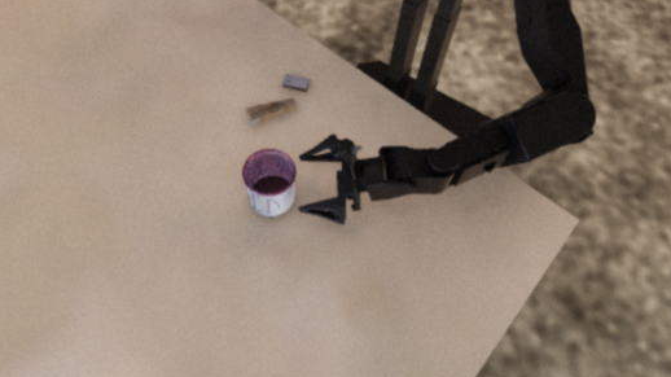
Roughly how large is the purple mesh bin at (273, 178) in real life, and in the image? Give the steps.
True size: about 11.9 cm
Edge pixels: (269, 149), (269, 216)
Apparent size = 216 - 149 = 67 px
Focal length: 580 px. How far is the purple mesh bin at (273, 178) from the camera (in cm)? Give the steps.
Depth = focal length * true size / apparent size = 580 * 11.9 / 67 = 103.0 cm
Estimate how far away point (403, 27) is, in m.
1.612
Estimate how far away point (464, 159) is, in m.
0.948
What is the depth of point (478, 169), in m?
0.981
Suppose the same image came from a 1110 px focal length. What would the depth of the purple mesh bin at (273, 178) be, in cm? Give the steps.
Depth = focal length * true size / apparent size = 1110 * 11.9 / 67 = 197.1 cm
